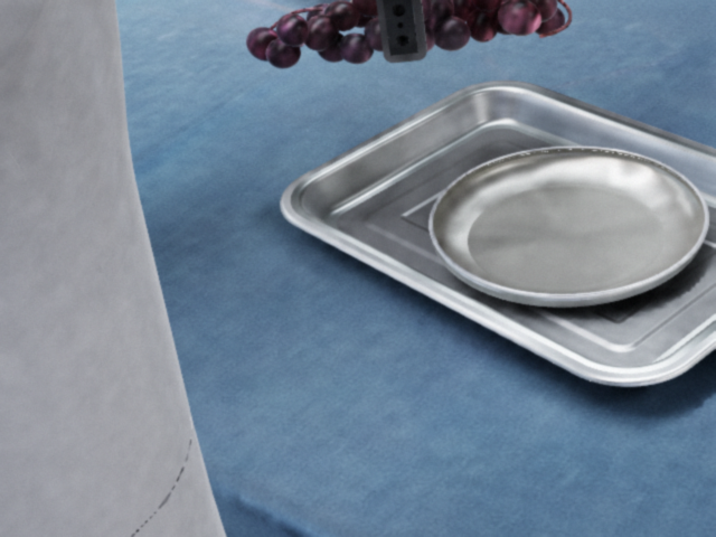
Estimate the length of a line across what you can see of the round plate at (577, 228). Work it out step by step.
True size ≈ 13.8 cm
Opposite edges: (429, 234), (709, 218)
Apparent size = √((709 − 429)² + (234 − 218)²) = 280 px
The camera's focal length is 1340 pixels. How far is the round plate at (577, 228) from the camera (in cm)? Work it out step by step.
Distance from the camera = focal length × true size / apparent size = 1340 × 13.8 / 280 = 66.0 cm
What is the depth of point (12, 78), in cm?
21.2
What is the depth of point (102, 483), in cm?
31.5
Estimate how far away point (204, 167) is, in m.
0.779
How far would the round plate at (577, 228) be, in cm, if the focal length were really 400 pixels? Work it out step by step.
Distance from the camera = focal length × true size / apparent size = 400 × 13.8 / 280 = 19.7 cm
